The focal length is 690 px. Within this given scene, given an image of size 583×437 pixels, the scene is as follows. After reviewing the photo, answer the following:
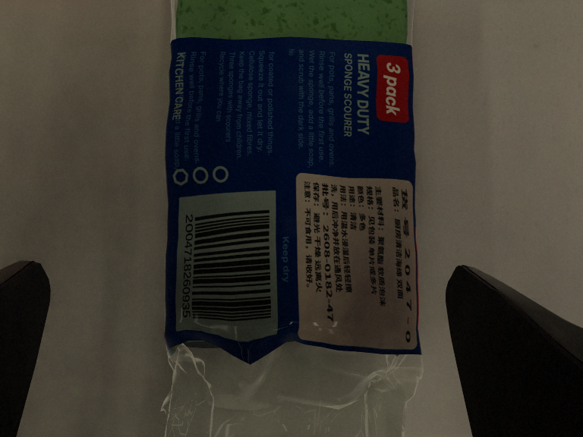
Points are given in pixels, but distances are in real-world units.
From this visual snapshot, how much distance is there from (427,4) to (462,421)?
0.162m

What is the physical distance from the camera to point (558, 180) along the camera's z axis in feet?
0.879

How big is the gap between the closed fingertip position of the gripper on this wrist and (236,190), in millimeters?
55

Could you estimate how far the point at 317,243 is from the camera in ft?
0.632

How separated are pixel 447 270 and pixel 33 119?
0.166 m

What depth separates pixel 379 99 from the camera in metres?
0.204

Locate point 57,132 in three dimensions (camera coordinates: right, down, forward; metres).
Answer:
(-0.088, -0.032, 0.259)

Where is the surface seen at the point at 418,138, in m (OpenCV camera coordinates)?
(0.049, -0.031, 0.267)

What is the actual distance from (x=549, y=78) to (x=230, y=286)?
165mm

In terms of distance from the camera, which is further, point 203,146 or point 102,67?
point 102,67

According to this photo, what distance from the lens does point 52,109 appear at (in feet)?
0.853

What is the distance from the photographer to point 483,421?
0.432 feet

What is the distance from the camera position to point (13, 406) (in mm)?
131

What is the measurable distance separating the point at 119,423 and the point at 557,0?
0.237 meters

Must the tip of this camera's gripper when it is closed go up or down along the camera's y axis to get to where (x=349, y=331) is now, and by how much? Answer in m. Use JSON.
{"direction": "down", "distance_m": 0.023}

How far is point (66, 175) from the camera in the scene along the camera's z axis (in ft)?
0.841

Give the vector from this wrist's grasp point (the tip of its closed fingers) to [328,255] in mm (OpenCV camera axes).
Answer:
(19, 3, 50)

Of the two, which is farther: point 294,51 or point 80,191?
point 80,191

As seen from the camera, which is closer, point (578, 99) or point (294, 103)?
point (294, 103)

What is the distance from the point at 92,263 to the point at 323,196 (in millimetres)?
101

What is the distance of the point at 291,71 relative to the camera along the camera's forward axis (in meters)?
0.203

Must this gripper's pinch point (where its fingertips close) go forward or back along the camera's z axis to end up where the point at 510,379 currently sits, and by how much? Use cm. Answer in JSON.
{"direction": "back", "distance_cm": 2.3}

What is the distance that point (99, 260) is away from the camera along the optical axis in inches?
9.93

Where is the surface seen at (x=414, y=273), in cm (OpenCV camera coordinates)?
(3.5, 1.6, 19.7)

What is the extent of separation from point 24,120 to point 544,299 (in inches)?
8.16

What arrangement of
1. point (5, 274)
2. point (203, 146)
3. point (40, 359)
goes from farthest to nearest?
point (40, 359), point (203, 146), point (5, 274)

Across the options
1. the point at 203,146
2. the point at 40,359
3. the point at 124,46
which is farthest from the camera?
the point at 124,46
